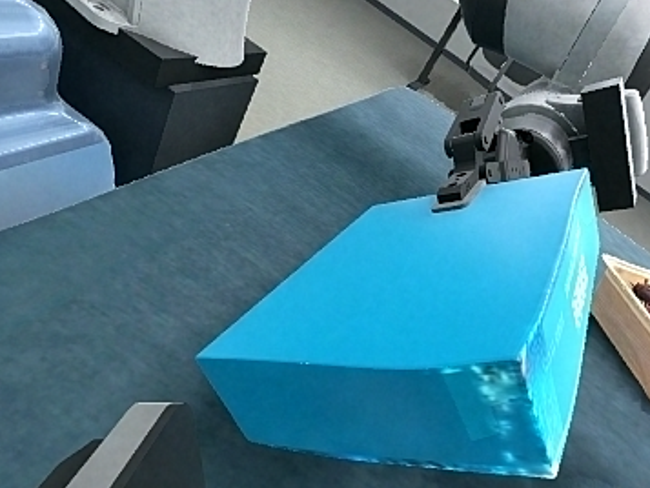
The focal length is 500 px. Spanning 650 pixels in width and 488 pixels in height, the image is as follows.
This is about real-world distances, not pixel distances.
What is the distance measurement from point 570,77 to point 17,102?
433 millimetres

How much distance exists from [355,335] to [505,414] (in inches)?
2.27

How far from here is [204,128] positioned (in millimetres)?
561

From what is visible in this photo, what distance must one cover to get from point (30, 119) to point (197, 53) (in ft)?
0.490

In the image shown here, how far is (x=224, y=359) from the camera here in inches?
7.85

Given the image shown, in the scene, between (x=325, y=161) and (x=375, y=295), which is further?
(x=325, y=161)

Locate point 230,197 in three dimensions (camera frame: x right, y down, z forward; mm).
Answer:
(-67, -32, 386)

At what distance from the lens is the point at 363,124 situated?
2.106 ft

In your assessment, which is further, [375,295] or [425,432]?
[375,295]

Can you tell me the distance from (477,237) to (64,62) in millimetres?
460

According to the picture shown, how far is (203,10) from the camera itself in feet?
1.561

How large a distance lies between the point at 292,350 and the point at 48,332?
124mm

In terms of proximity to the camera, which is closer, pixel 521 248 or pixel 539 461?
pixel 539 461

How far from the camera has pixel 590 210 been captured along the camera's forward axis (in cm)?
24.7

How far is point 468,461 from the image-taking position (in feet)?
0.528

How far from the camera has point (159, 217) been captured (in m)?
0.334

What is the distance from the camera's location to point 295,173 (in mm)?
461

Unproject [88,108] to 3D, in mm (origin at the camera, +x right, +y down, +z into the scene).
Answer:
(-221, -127, 528)

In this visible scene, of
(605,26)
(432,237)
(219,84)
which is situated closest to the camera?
(432,237)

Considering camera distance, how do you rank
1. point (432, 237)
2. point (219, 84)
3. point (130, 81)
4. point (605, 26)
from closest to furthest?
point (432, 237), point (605, 26), point (130, 81), point (219, 84)

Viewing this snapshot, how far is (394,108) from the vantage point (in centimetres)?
76.1

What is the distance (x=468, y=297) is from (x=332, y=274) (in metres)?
0.085

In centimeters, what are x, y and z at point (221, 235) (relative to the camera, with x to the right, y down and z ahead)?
(-6.6, -0.4, 34.7)
